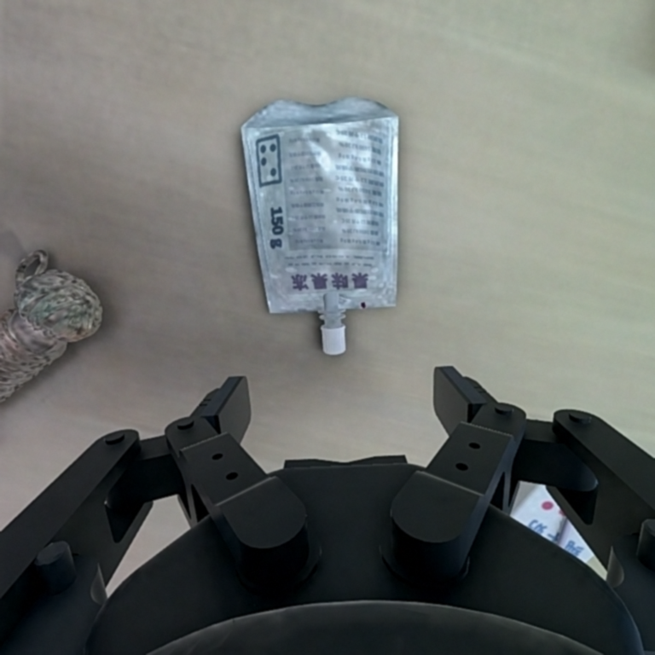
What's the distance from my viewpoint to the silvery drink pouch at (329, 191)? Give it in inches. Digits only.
7.0
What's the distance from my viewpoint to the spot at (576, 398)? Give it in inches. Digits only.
9.0
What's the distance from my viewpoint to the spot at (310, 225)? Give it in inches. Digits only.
7.2
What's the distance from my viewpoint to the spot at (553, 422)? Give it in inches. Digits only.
3.8
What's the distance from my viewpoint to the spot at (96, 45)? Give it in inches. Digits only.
7.3
